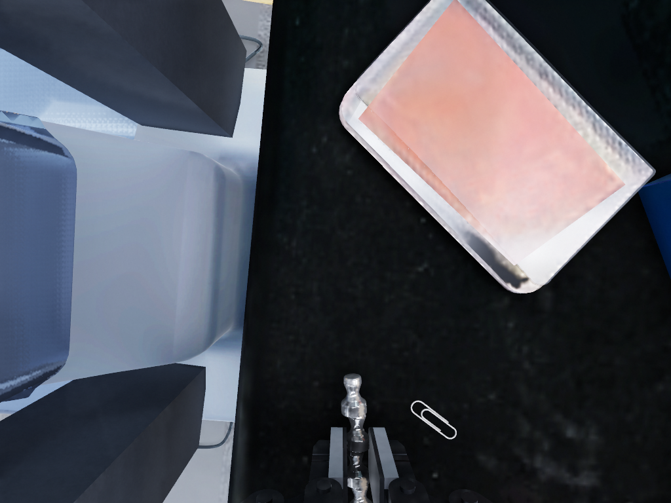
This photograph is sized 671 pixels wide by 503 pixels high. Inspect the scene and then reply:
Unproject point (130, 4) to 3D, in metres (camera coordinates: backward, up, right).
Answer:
(-0.288, 0.186, -0.154)

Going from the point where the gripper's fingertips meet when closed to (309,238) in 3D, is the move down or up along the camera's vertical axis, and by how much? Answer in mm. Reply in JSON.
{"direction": "up", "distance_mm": 93}

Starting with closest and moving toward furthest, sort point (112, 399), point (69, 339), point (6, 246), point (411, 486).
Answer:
point (411, 486)
point (6, 246)
point (69, 339)
point (112, 399)

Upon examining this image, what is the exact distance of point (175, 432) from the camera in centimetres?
51.1

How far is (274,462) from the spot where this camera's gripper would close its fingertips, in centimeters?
5.6

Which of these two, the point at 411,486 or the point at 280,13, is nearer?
the point at 411,486

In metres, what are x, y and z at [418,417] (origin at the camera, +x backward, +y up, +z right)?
(-0.193, -0.083, 0.042)

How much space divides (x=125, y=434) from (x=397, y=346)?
357mm

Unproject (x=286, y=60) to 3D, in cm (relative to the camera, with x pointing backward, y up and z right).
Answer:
(-18.5, 9.2, -2.4)

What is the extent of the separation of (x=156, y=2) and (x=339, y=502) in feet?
1.261

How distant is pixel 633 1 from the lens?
18.3cm

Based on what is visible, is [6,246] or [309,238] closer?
[309,238]

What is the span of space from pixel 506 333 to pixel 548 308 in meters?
0.024

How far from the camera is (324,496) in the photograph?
0.396 ft

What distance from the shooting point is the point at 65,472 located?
13.16 inches

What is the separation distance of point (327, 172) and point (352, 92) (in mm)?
38

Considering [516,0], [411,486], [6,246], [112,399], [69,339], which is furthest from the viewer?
[112,399]

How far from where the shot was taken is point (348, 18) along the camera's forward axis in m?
0.184

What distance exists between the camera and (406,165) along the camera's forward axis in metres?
0.176

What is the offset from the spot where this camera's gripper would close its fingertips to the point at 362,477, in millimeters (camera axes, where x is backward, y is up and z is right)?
(-2, -9, 2)

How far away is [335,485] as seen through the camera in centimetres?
12.6

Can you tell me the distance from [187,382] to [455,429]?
45.2cm

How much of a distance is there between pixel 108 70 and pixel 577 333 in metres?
0.429

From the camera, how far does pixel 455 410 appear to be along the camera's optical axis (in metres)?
0.193

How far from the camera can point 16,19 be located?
279mm

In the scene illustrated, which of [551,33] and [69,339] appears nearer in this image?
[551,33]

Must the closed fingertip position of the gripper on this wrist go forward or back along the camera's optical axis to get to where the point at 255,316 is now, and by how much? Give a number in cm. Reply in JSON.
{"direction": "forward", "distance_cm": 2.9}
